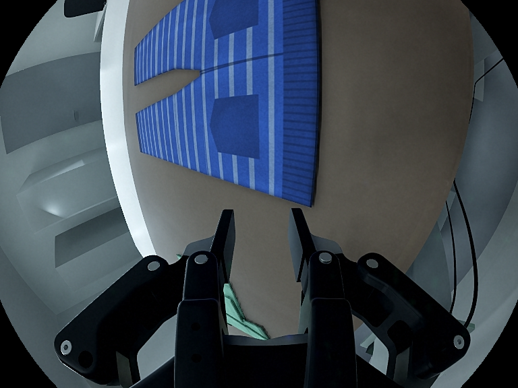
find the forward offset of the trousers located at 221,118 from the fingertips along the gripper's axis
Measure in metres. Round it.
about 0.13 metres
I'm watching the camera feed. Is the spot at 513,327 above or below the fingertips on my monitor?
below
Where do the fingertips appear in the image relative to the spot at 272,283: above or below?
above
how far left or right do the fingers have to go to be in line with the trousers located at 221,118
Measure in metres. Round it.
0.05 metres left
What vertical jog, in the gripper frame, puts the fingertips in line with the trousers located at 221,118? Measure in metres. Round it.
0.05 metres up
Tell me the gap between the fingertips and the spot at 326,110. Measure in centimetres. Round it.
about 10 centimetres
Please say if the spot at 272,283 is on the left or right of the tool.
right
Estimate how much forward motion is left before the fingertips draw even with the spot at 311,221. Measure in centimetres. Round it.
about 6 centimetres
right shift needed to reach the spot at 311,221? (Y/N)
Y
